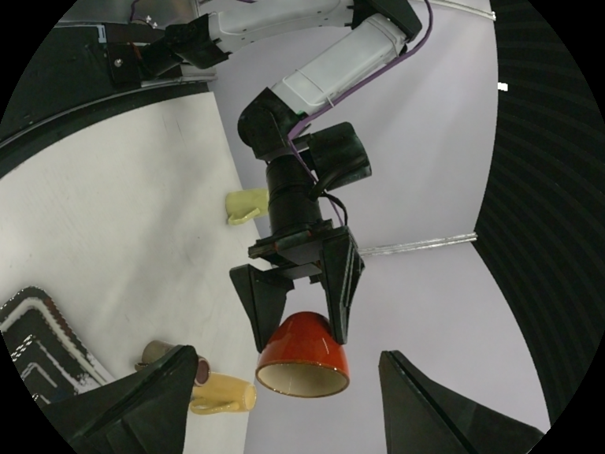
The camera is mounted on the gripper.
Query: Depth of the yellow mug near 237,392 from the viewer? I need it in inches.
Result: 11.3
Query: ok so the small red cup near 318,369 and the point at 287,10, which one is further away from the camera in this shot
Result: point at 287,10
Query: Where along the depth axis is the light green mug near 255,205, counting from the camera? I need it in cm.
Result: 53.7
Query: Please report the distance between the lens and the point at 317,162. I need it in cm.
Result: 23.0
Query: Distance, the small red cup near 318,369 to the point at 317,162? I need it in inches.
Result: 7.9
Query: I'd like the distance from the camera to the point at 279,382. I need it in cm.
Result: 14.4
